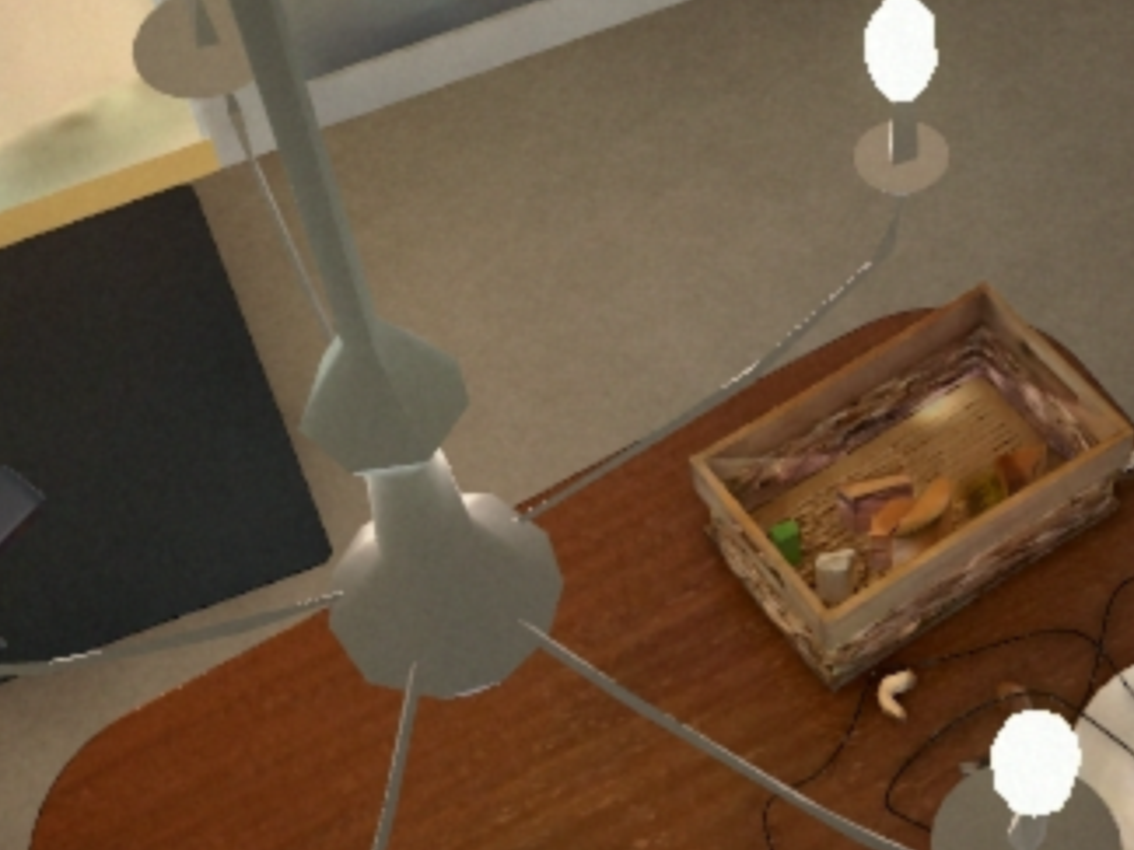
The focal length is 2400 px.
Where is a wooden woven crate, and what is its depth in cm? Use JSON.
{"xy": [782, 473], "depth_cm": 204.5}
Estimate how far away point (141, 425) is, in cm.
314.2
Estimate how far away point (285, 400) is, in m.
3.144
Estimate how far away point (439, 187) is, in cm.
331.3
